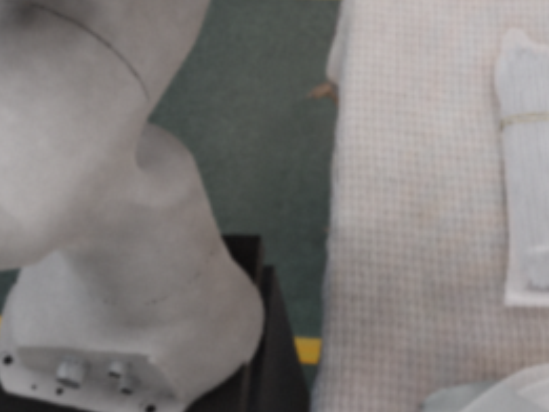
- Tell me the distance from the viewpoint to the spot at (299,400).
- 113.1 cm
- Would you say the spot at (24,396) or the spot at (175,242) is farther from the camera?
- the spot at (24,396)
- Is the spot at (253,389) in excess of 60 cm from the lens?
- yep
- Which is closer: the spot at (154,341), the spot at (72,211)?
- the spot at (72,211)
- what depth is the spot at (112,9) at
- 59.5 cm
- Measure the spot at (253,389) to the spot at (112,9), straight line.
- 40.6 cm
